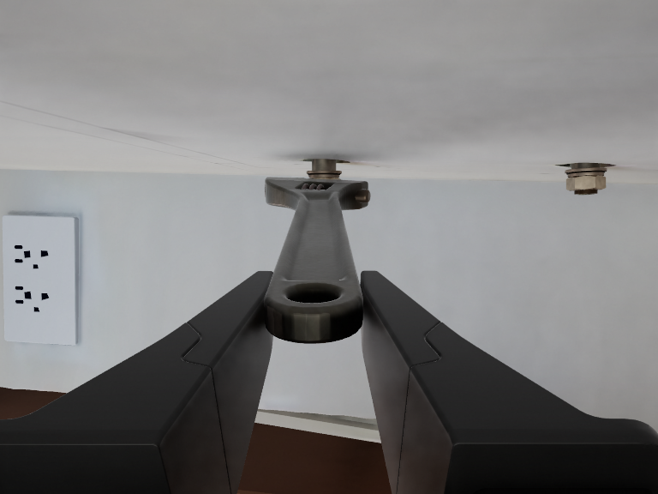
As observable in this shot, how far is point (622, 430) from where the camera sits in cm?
7.4

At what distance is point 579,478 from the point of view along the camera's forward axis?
0.076 metres

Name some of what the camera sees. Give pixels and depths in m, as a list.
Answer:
- dark adjustable wrench (317,290): 0.131 m
- nut (575,181): 0.290 m
- white wall socket (54,266): 0.533 m

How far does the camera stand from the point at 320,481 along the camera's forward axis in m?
1.260

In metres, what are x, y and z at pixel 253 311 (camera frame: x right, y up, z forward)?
(-0.015, -0.013, 0.116)

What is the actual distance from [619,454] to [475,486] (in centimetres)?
1.8

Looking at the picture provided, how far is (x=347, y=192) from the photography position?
0.266 meters

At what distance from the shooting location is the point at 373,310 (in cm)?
11.9

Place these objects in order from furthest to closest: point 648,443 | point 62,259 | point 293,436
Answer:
1. point 293,436
2. point 62,259
3. point 648,443

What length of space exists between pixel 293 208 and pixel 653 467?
0.653 feet

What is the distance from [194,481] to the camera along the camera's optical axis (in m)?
0.087

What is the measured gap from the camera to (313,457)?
1.399m

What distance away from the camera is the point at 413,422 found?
9.2cm

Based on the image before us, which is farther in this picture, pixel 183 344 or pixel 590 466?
pixel 183 344

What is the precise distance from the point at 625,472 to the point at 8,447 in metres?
0.077

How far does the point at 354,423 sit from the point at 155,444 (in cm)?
96.8

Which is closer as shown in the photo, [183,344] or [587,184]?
[183,344]

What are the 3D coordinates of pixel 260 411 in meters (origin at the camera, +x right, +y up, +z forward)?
(-0.116, -0.279, 1.010)
